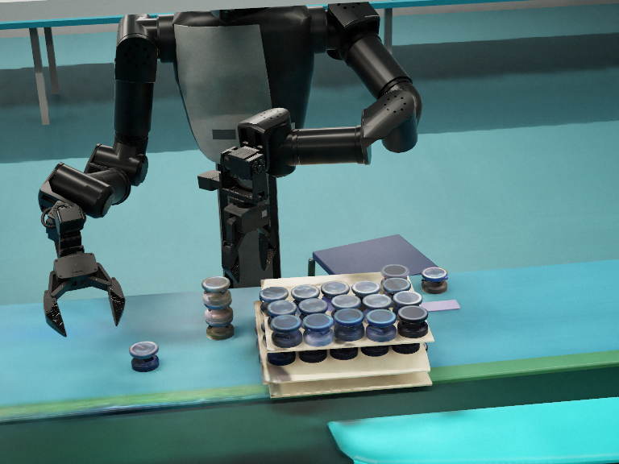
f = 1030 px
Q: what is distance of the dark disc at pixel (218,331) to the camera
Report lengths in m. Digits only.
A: 2.24
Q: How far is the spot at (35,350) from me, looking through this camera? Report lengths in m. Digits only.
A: 2.23
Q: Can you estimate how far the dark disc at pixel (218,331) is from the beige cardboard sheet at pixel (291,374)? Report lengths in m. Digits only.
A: 0.27
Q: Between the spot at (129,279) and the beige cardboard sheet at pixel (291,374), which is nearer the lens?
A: beige cardboard sheet at pixel (291,374)
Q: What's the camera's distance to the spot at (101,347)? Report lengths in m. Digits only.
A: 2.23
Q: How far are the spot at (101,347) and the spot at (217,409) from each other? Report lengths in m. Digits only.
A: 0.36
